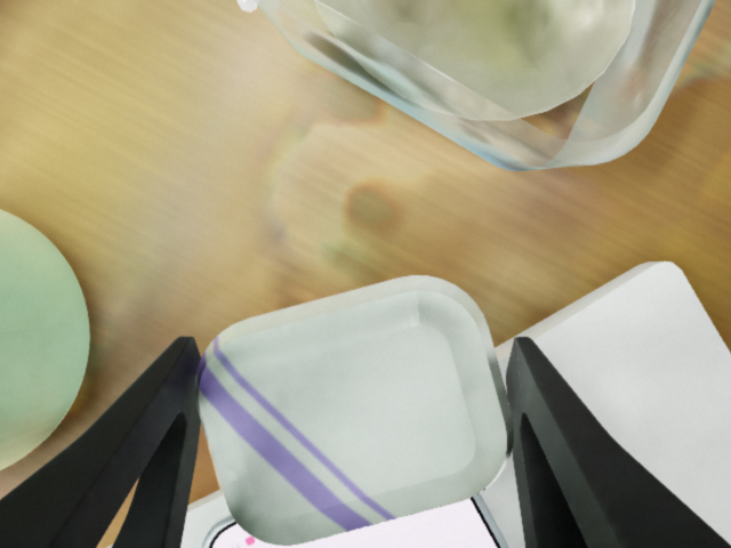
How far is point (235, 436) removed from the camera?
0.376 ft

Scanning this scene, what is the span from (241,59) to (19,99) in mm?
66

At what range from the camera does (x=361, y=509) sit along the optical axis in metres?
0.115

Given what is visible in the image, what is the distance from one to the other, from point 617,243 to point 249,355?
114 mm

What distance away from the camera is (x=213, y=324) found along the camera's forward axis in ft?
0.576

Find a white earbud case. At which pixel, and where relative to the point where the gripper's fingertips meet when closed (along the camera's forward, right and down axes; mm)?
(355, 442), offset (-13, 0, 15)

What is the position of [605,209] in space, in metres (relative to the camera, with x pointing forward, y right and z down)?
(0.172, 0.070, -0.019)

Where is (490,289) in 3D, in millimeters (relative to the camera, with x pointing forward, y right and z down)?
(173, 37, 5)

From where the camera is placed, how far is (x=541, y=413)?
0.102 m

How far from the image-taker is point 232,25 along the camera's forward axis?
0.175m

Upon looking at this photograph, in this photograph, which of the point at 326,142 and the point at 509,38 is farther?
the point at 326,142

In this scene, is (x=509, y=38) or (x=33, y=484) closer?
(x=33, y=484)

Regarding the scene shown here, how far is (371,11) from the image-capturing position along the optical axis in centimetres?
14.8

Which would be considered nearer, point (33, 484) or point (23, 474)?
point (33, 484)

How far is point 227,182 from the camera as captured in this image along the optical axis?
0.576 ft

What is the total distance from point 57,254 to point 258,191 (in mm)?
59

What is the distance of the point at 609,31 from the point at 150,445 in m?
0.145

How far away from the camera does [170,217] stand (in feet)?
0.578
